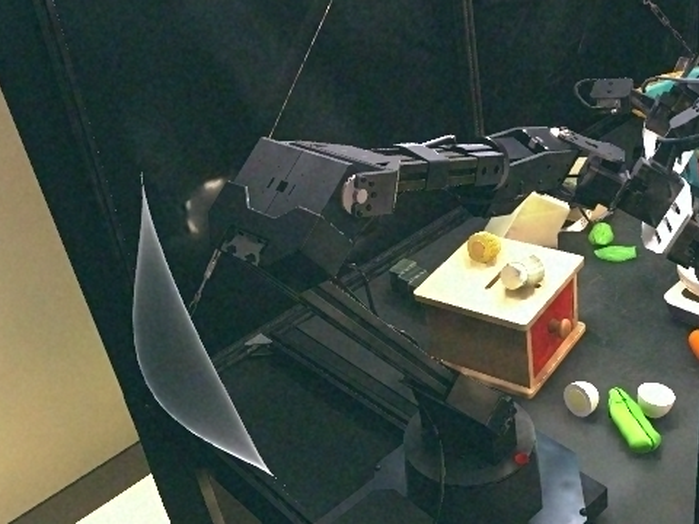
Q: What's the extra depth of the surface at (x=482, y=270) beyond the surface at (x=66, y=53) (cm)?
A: about 17.4 cm
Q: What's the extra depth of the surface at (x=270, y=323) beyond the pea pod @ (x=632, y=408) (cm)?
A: about 26.0 cm
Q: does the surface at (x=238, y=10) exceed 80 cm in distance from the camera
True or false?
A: true
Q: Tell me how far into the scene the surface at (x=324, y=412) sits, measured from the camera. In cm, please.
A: about 105.5 cm
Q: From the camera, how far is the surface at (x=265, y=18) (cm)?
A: about 105.1 cm
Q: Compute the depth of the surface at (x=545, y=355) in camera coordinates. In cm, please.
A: about 103.3 cm
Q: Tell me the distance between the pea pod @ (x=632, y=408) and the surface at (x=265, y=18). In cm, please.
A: about 61.5 cm
